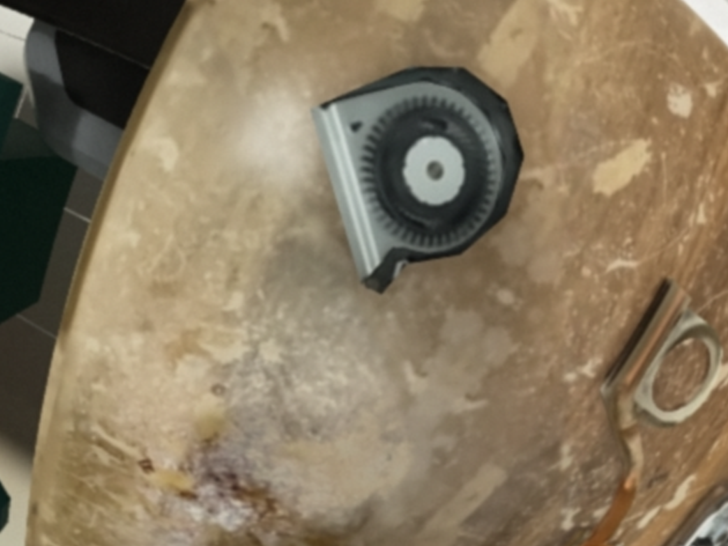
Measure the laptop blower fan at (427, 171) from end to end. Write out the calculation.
Physical size: about 5.3 cm
Edge pixels: (398, 72), (453, 255)
Size in pixels = sqrt((453 - 398)^2 + (255 - 72)^2) = 191 px
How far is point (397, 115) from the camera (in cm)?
11.6
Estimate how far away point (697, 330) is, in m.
0.14
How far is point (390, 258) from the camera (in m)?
0.13
